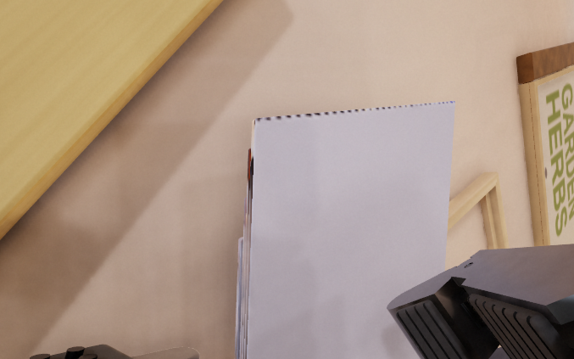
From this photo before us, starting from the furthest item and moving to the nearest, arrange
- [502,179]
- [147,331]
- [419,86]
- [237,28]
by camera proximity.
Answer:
[502,179]
[419,86]
[237,28]
[147,331]

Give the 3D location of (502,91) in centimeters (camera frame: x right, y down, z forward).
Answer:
(23.8, -9.5, 27.7)

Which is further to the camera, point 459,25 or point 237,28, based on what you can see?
point 459,25

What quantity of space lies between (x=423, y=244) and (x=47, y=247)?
16.9 centimetres

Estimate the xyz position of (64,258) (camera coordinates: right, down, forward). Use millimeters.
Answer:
(-80, 30, 108)

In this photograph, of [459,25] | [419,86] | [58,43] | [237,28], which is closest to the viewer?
[58,43]

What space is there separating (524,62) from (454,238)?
0.733 feet

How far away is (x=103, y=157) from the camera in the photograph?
114 mm

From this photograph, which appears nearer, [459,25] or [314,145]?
[314,145]

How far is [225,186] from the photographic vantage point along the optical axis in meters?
0.136

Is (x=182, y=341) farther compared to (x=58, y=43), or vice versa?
(x=182, y=341)

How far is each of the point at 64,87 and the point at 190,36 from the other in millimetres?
57

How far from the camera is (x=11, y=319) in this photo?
10.1cm

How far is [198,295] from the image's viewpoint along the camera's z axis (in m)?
0.129

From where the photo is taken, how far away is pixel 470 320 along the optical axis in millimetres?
73

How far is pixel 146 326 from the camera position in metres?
0.119

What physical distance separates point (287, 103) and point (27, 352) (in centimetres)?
14.6

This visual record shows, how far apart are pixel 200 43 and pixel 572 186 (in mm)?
554

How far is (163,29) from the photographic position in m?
0.105

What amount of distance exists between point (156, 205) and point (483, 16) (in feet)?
1.083

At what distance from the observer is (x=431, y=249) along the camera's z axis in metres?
0.151

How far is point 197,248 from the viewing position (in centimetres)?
12.9

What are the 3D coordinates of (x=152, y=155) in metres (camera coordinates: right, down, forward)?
(-0.055, -0.009, 0.122)
